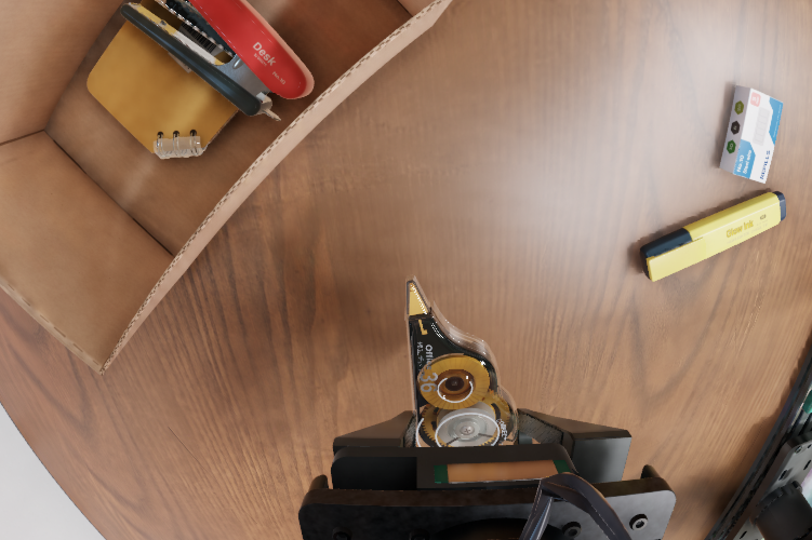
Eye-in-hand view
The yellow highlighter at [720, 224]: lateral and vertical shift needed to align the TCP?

15.8 cm to the right / 9.7 cm up.

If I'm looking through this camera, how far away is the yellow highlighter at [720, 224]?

22.3 cm.

